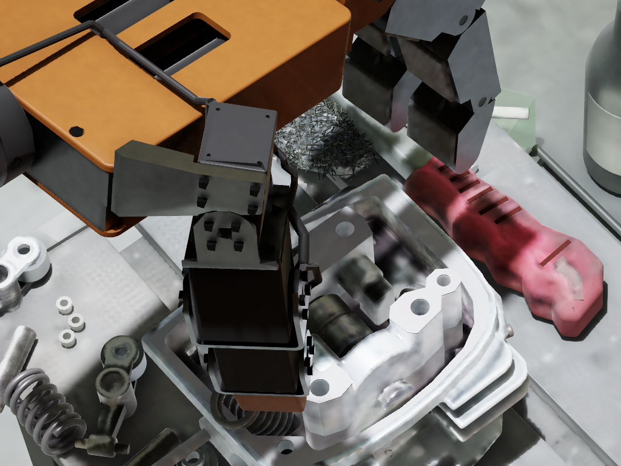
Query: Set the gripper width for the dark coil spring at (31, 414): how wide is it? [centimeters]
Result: 2.3
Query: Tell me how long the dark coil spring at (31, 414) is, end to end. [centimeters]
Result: 4.1
